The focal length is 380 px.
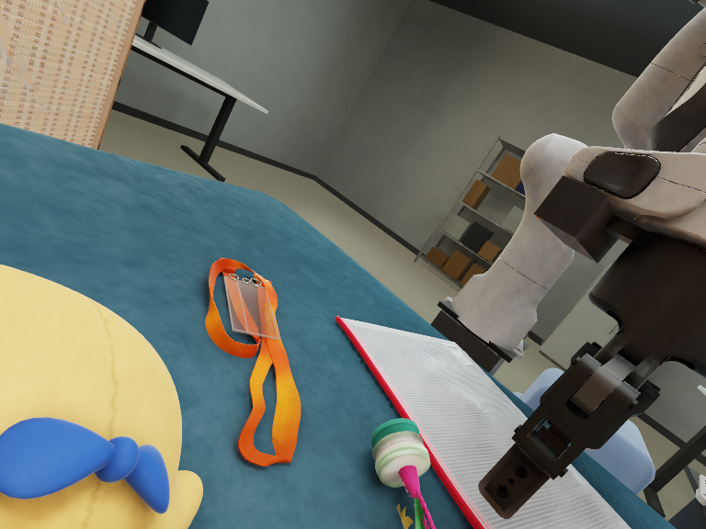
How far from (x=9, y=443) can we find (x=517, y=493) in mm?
217

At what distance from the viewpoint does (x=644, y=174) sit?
194 mm

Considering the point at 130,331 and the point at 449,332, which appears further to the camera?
the point at 449,332

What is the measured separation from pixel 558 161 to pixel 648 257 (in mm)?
540

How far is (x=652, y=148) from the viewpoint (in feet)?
0.919

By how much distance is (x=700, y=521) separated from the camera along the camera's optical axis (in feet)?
1.950

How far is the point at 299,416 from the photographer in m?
0.282

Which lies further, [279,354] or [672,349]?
[279,354]

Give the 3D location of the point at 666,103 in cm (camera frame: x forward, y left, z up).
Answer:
(56.1, -45.9, 23.6)

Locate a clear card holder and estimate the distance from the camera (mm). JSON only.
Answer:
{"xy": [251, 318], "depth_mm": 358}

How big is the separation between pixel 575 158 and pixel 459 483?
0.861 ft

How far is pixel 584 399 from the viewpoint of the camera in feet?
0.557

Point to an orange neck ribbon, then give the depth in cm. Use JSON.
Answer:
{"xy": [288, 434], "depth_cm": 26.4}

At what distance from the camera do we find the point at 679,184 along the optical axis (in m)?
0.183

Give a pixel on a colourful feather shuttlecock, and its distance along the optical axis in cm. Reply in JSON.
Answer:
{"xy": [392, 450], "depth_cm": 26.4}

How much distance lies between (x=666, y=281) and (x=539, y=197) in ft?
1.822

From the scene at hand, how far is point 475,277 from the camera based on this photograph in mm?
783

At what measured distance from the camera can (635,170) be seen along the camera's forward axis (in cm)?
19.9

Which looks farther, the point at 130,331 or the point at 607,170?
the point at 607,170

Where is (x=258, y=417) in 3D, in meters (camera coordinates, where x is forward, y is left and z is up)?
(0.258, 0.063, -0.103)
